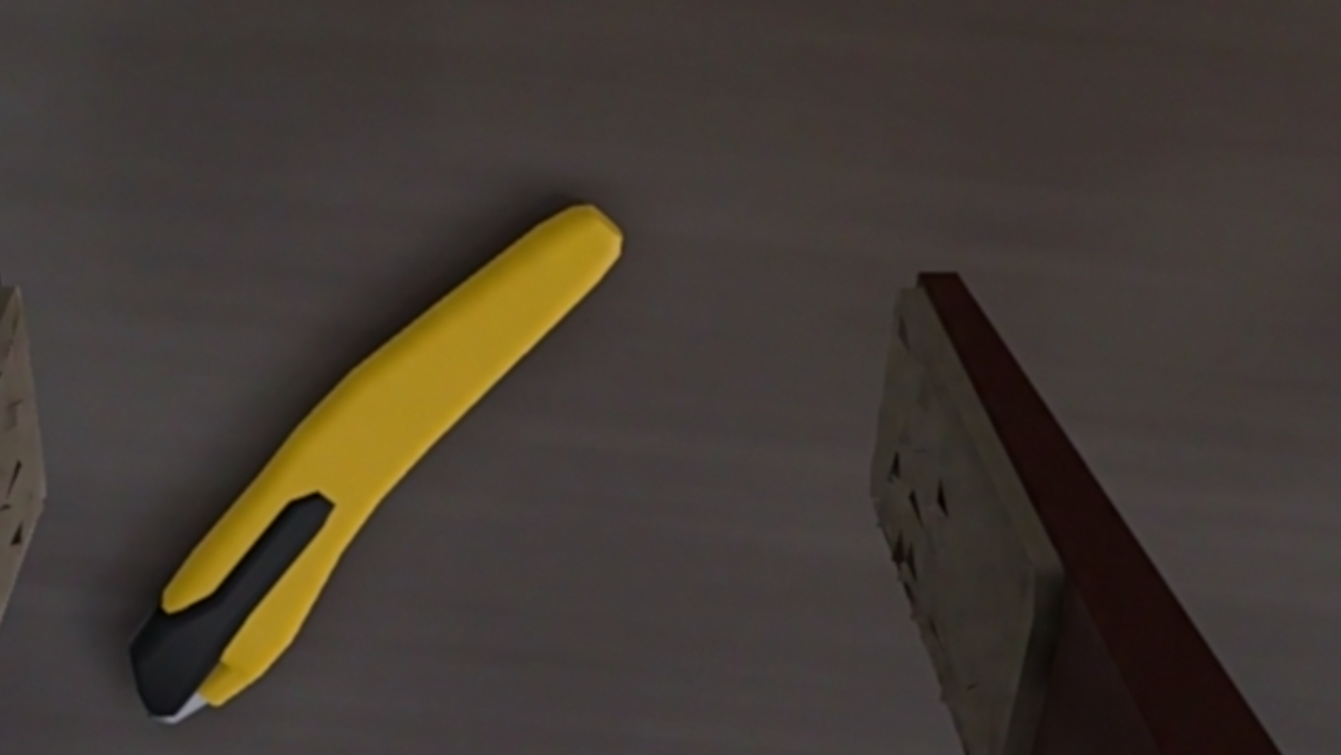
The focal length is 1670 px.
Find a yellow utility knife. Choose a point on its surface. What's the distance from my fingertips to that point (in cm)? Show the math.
Where the fingertips would meet: at (457, 390), depth ≈ 15.0 cm
Yellow utility knife: at (274, 518), depth ≈ 24.1 cm
Ahead = object depth − fingertip depth = 24.1 − 15.0 = 9.1 cm
Right of the fingertips ≈ -2.6 cm
Down from the fingertips ≈ 2.8 cm
Distance = √(ahead² + right² + down²) = √(9.1² + (-2.6)² + 2.8²) = 9.9 cm
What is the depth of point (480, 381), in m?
0.233
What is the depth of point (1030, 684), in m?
0.114
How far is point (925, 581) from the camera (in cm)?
13.6
